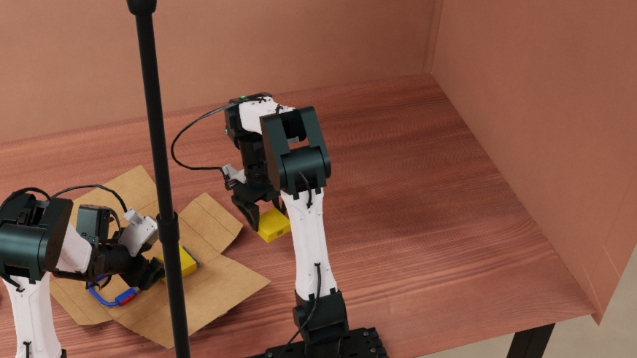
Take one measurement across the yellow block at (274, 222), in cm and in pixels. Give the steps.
Real size: about 6.7 cm
Endpoints: (256, 232), (286, 217)
Size in the image = sqrt((286 - 256)^2 + (232 - 217)^2) = 34 px
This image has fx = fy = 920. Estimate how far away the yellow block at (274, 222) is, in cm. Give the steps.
Depth = focal length * real size / size in the image = 920 * 6.7 / 34 = 181.3 cm
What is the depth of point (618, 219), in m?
1.682
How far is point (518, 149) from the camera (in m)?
1.980
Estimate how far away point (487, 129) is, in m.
2.100
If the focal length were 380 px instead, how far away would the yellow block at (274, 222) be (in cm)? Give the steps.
Depth = focal length * real size / size in the image = 380 * 6.7 / 34 = 74.9 cm
